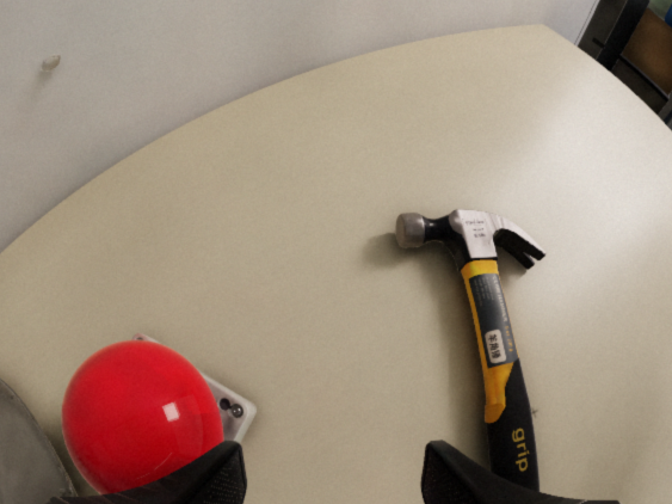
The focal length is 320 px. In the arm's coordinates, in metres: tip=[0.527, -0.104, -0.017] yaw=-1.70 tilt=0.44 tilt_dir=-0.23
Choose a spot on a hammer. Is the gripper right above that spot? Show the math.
Hammer: pixel (509, 395)
Where the gripper would land: (329, 440)
Error right in the image ≈ 0.103 m
Error up in the image ≈ 0.018 m
Image right, in the arm's axes = (cos(yaw), sin(yaw)) = (cos(-1.70), sin(-1.70)) = (-0.129, -0.992)
Image up, in the arm's axes = (-sin(yaw), cos(yaw)) = (0.992, -0.129)
Move = error right × image right + error up × image up = 0.103 × (-0.129, -0.992) + 0.018 × (0.992, -0.129) = (0.005, -0.104) m
Target = tip + move = (0.527, -0.104) + (0.005, -0.104) = (0.532, -0.208) m
Distance to move = √(0.005² + (-0.104)²) = 0.104 m
Lined up (within 0.02 m)? 0.104 ≥ 0.02, so no
